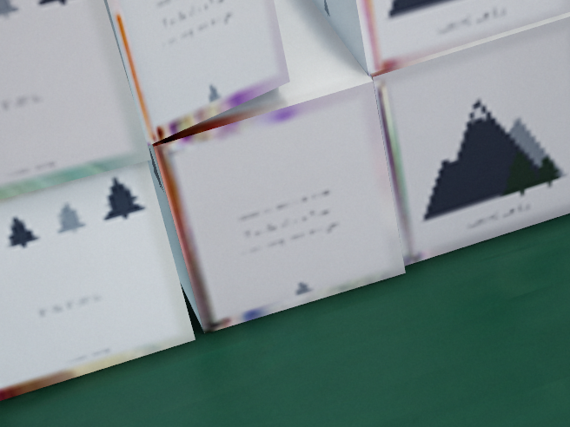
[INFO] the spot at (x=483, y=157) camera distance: 75.5 cm
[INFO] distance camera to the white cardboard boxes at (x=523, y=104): 74.4 cm
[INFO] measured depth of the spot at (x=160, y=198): 74.6 cm
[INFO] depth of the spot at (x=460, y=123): 73.9 cm
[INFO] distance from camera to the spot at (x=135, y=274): 73.0 cm
